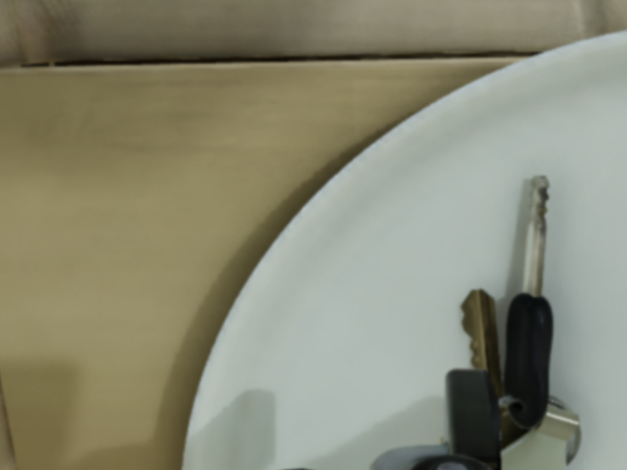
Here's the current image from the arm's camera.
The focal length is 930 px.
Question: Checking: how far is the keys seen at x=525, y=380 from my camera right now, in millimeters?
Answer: 216 mm

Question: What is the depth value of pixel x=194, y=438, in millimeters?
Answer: 234 mm

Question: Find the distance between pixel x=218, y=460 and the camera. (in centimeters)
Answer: 24.3 cm

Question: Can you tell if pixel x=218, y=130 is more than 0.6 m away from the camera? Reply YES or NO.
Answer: NO

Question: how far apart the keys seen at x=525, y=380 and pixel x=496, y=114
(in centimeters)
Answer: 6.3 cm

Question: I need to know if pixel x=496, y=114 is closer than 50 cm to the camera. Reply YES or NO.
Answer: YES

